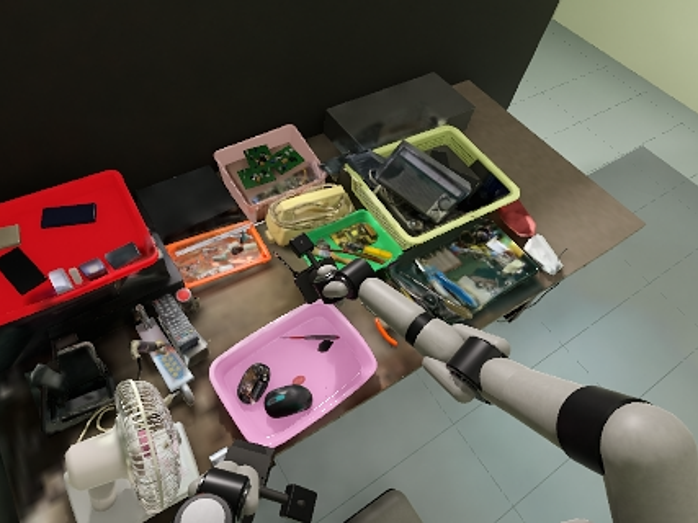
Depth to the remote control located at [180, 326], please. (in inches) No need to be exact.
=> About 37 inches
Depth to the pink plastic tray located at [331, 376], please. (in inches) No need to be exact.
=> About 40 inches
Depth to the red tray located at [72, 250], please. (in inches) No need to be exact.
=> About 36 inches
Depth to the white desk fan located at [115, 463], please. (in inches) No need to be exact.
=> About 26 inches
Depth to the light green basket located at [468, 157], please. (in inches) No need to be exact.
=> About 54 inches
Depth to the dark green tool tray located at [445, 260], please. (in inches) No need to be exact.
=> About 48 inches
